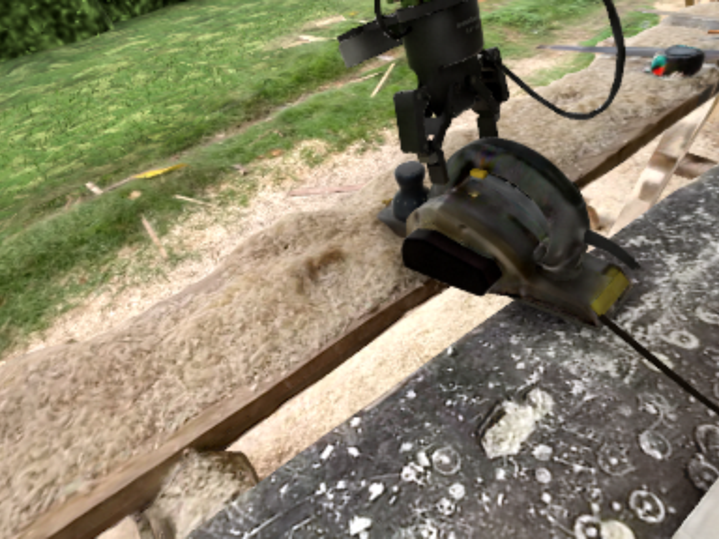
- Find how much deeper point (233, 302) is than point (58, 401) in this image. I need it in centimetres. Number only.
= 9.0
- Where along the depth axis is point (364, 249), counting from the camera? I need it in centimetres. Number only.
= 59.5
- Compute the depth of point (117, 319) in camera coordinates. I need it in centimetres. Number only.
= 187.8
